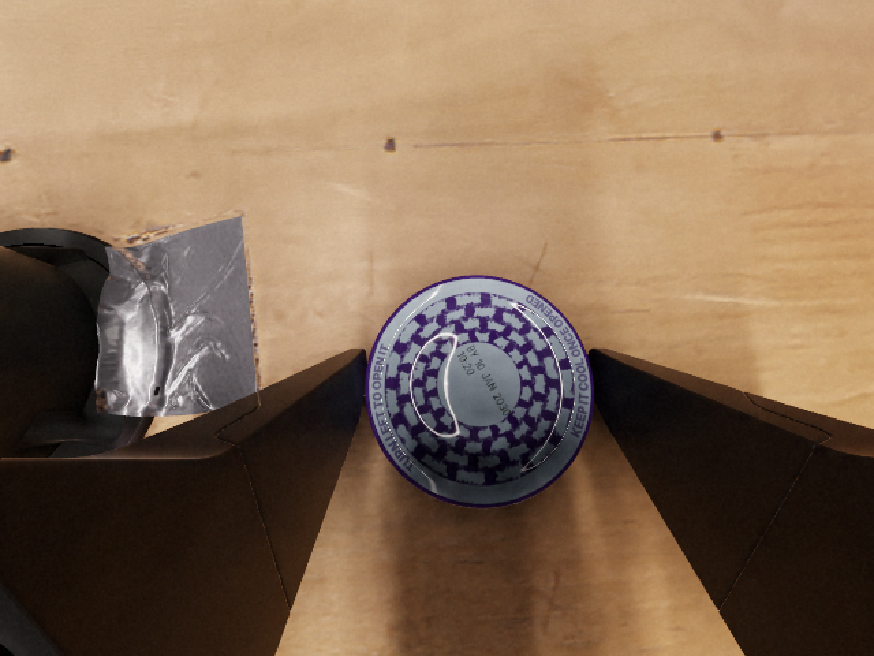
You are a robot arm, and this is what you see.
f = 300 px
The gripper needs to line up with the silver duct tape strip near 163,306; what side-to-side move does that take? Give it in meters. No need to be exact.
0.11 to the left
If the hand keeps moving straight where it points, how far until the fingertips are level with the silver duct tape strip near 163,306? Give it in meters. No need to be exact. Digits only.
0.02
